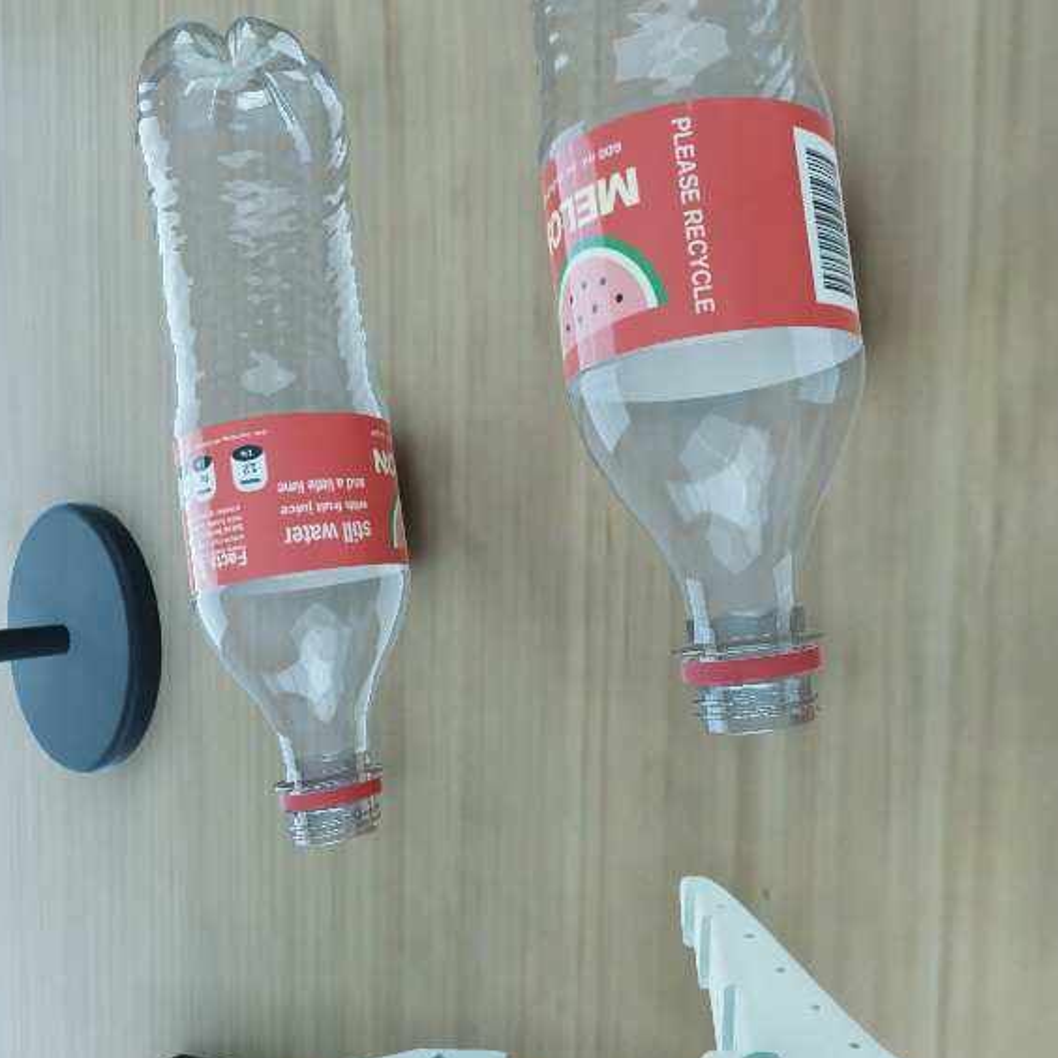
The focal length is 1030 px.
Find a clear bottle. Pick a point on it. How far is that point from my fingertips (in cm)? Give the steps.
Where the fingertips would meet: pixel (596, 882), depth ≈ 19.5 cm
Clear bottle: pixel (693, 216), depth ≈ 19.3 cm
Ahead = object depth − fingertip depth = 19.3 − 19.5 = -0.2 cm
Right of the fingertips ≈ 1.8 cm
Down from the fingertips ≈ -12.6 cm
Straight-line distance = √(ahead² + right² + down²) = √((-0.2)² + 1.8² + (-12.6)²) = 12.7 cm
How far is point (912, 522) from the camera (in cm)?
23.1
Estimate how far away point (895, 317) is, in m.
0.232
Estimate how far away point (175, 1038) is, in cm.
43.2
